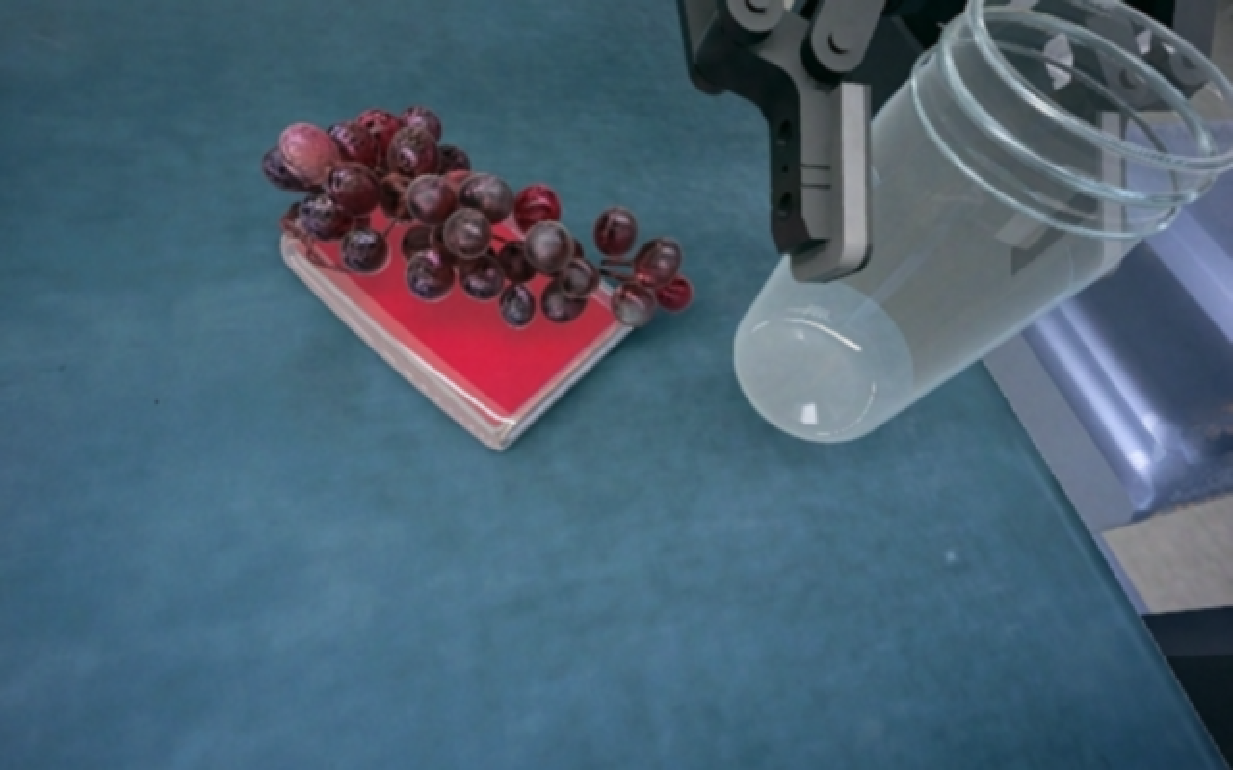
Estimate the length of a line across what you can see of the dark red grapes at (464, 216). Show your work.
Physical size ≈ 16.4 cm
Opposite edges: (267, 151), (693, 293)
Size in pixels = √((693 − 267)² + (293 − 151)²) = 449 px
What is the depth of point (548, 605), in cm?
19.0
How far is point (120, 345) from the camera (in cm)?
20.6
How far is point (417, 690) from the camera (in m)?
0.172
